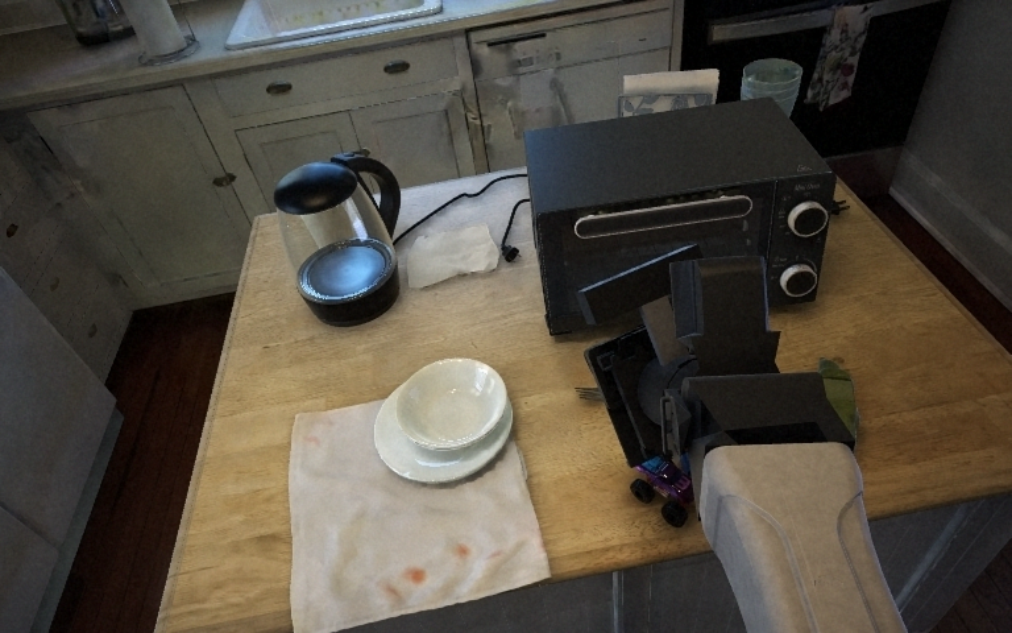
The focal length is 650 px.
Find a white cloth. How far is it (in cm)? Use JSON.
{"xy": [436, 267], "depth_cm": 104.1}
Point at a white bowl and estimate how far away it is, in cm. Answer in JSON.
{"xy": [472, 409], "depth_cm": 82.0}
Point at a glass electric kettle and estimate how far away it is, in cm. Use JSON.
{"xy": [319, 232], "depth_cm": 86.8}
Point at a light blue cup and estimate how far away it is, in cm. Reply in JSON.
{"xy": [766, 70], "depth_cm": 110.4}
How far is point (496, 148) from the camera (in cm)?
217.2
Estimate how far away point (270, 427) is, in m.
0.860
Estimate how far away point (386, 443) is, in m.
0.796
